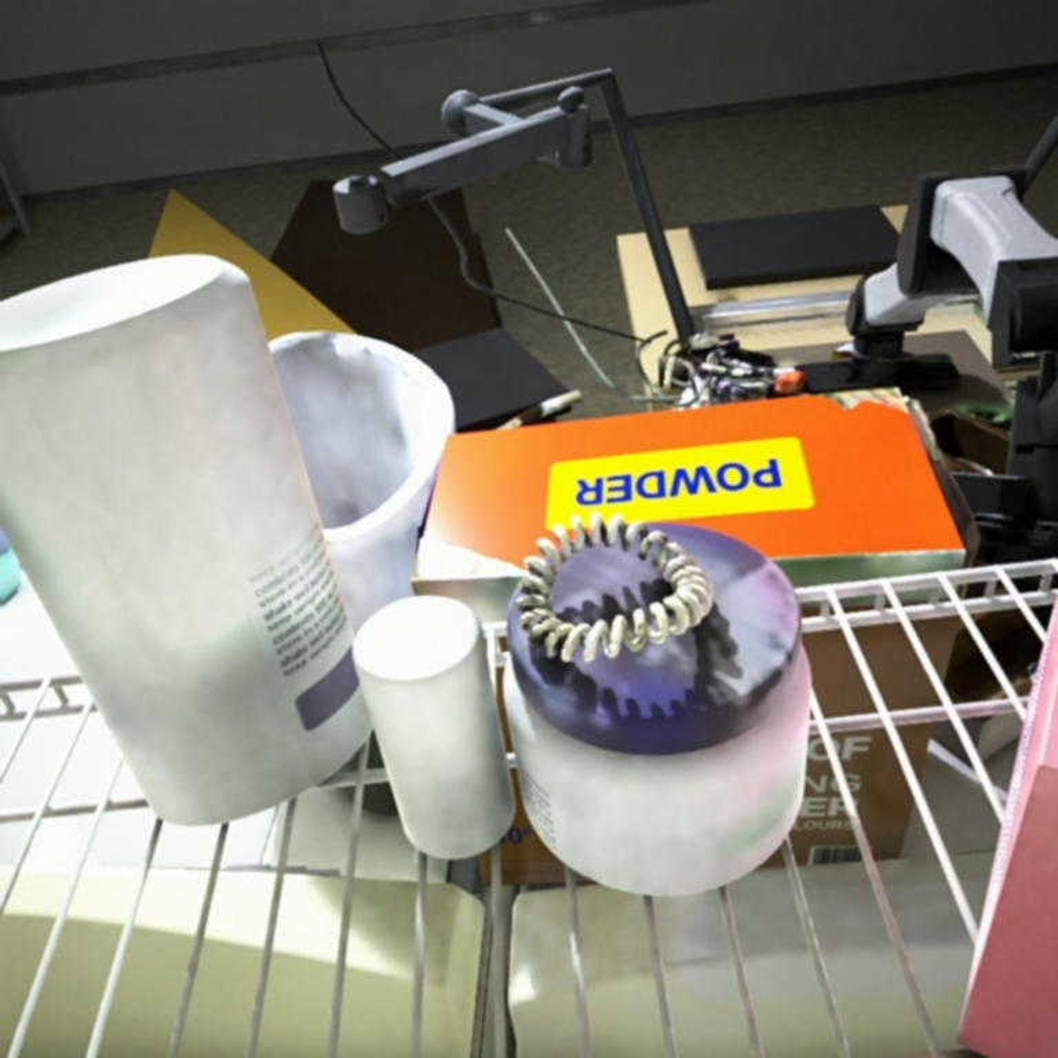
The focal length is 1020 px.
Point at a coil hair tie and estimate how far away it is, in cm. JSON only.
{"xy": [679, 608], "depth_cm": 30.5}
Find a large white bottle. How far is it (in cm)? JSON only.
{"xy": [167, 383], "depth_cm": 29.2}
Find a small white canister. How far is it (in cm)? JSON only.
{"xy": [430, 732], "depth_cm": 32.6}
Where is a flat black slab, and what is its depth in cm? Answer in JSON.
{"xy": [843, 230], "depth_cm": 176.3}
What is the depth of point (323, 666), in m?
0.379
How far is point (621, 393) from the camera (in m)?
1.331
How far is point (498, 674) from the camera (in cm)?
57.9
